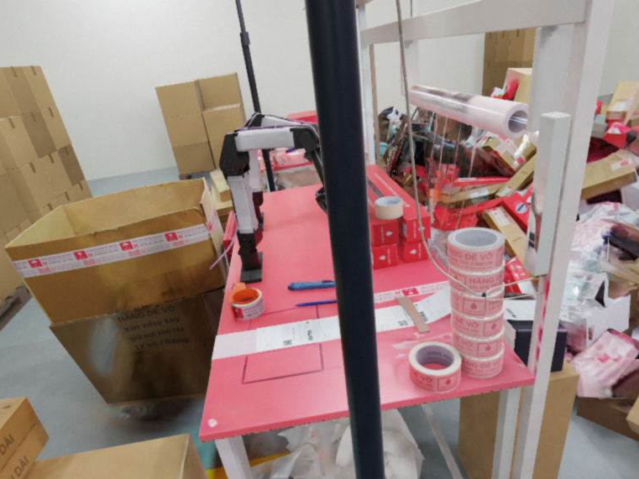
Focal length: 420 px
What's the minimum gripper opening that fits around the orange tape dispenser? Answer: ~9.7 centimeters
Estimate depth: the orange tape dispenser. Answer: ~117.6 centimeters
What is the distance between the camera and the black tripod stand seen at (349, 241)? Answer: ~36.0 centimeters
